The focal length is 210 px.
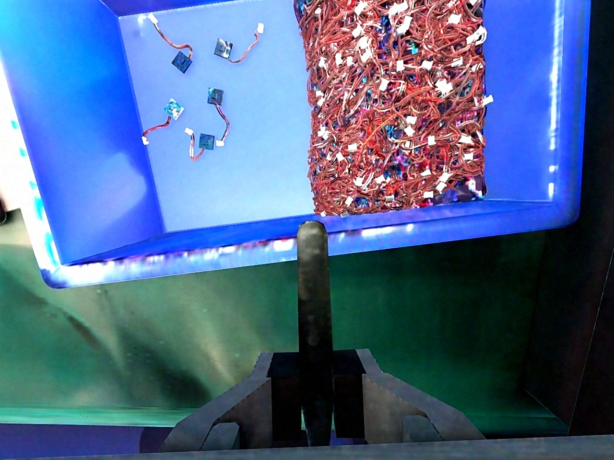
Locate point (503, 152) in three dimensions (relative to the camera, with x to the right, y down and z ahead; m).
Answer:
(0.105, -0.041, 0.115)

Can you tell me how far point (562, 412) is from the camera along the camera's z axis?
0.159 metres

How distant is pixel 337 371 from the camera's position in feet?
0.210

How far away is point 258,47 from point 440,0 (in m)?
0.109

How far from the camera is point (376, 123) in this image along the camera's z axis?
12.0 cm

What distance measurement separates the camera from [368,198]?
0.414ft

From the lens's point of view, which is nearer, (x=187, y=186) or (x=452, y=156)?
(x=452, y=156)

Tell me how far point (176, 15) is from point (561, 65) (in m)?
0.215

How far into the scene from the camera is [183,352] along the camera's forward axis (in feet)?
0.602

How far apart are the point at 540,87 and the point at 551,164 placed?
0.034m

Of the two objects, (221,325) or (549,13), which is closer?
(549,13)

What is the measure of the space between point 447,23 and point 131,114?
0.198 m

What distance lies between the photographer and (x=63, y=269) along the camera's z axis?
3.84 inches

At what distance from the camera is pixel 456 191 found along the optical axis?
0.425 ft

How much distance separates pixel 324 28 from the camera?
13.1 centimetres

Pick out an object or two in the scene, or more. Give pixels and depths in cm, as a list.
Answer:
- small wired board [224,45]: 14.5 cm
- black rounded bar [315,326]: 7.5 cm

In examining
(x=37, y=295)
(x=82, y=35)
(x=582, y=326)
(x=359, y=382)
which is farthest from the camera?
(x=37, y=295)

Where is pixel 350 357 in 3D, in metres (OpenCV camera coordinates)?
(0.015, 0.042, 0.072)
